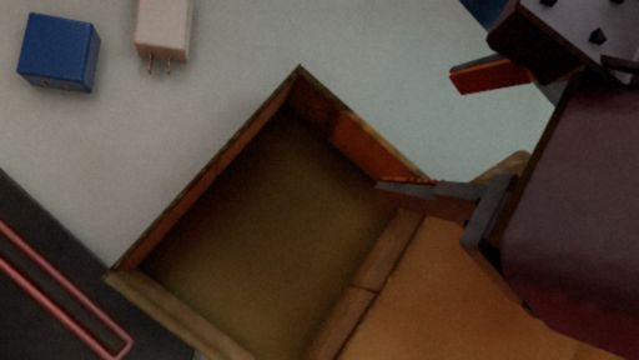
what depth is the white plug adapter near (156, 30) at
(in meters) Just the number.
0.252

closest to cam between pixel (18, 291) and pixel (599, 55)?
pixel (599, 55)

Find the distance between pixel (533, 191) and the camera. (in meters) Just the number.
0.093

